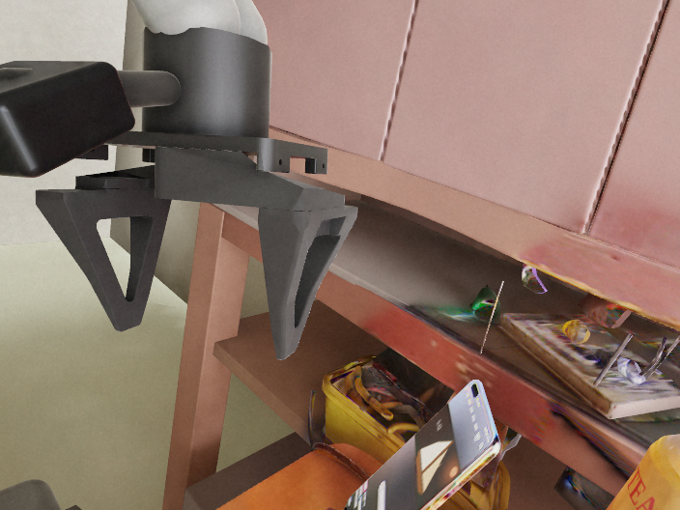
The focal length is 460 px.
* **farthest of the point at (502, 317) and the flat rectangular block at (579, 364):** The point at (502, 317).
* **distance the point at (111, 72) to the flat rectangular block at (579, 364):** 41 centimeters.
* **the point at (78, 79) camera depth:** 14 centimeters.
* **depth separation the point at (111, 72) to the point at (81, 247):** 8 centimeters.
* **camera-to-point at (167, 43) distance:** 20 centimeters.
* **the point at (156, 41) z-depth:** 20 centimeters.
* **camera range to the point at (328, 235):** 23 centimeters.
